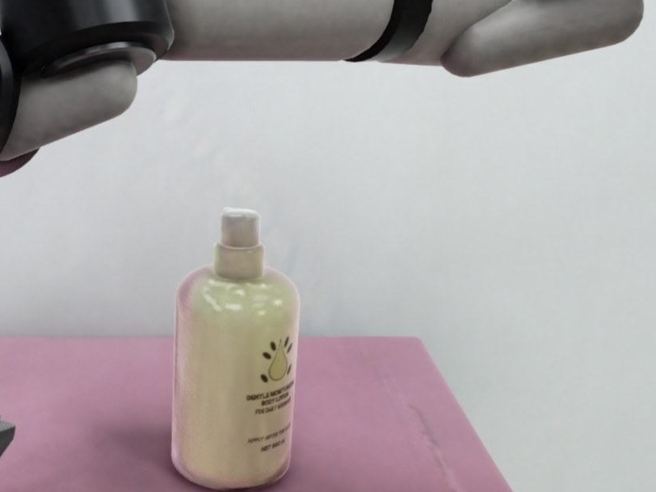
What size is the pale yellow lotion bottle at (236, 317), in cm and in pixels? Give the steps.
True size ≈ 18.0 cm
Opposite edges: (225, 490), (243, 209)
Apparent size = √((243 − 225)² + (490 − 209)²) = 282 px
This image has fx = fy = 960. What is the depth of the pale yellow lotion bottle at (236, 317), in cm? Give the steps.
Distance = focal length × true size / apparent size = 960 × 18.0 / 282 = 61.3 cm
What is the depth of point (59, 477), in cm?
62.8
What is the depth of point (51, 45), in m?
0.34
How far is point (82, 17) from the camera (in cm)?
33.6
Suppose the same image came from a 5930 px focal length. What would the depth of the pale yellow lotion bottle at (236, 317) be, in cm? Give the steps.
Distance = focal length × true size / apparent size = 5930 × 18.0 / 282 = 378.5 cm
